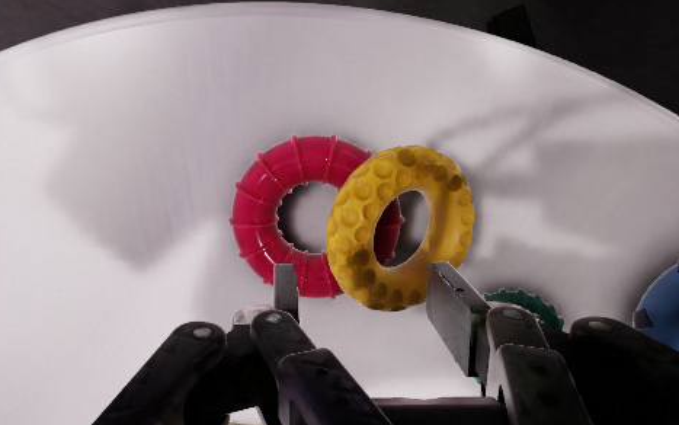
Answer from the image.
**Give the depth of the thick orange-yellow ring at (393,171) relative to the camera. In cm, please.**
It's 22.2 cm away.

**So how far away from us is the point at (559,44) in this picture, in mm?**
1282 mm or so.

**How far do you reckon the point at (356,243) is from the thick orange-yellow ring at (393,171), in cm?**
3.8 cm

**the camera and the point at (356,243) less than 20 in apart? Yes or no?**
yes

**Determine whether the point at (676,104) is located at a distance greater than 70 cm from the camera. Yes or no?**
yes

